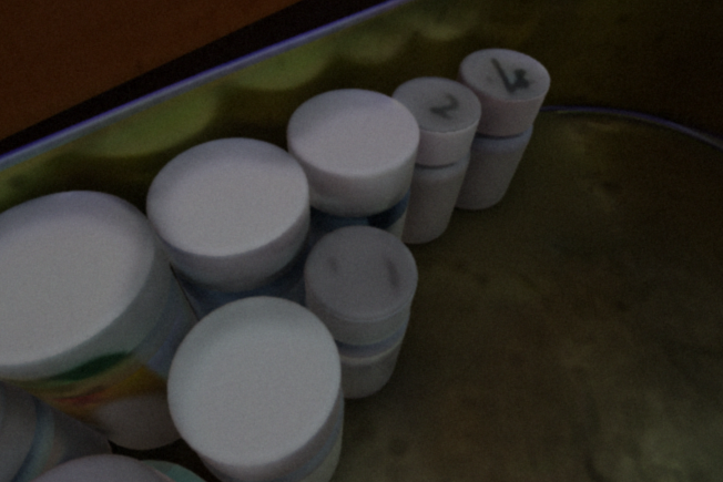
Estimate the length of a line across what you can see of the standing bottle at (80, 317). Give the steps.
Real size ≈ 3.6 cm
Edges: (37, 397), (139, 211)
Size in pixels = √((139 − 37)² + (397 − 211)²) = 212 px
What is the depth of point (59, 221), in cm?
8.0
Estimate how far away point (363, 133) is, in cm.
10.4
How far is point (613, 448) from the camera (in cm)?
11.5
